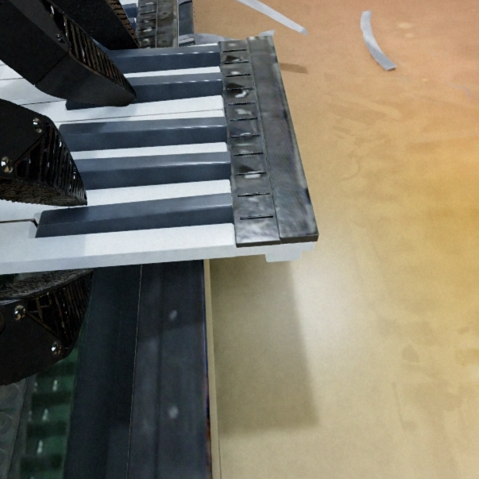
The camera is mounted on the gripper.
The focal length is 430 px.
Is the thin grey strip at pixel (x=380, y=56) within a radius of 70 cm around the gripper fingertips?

yes

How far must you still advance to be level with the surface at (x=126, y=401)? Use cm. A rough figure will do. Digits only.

3

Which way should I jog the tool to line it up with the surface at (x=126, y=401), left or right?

right

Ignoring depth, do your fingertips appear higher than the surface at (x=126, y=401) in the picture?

yes

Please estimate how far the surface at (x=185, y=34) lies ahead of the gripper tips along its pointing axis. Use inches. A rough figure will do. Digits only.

7

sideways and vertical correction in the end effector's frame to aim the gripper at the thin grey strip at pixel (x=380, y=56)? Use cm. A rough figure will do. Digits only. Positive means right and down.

(18, -16)

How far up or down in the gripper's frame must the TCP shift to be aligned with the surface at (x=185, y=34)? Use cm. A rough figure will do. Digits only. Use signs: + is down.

-17

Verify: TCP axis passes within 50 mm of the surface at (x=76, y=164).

yes

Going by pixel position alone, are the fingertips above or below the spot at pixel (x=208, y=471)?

above

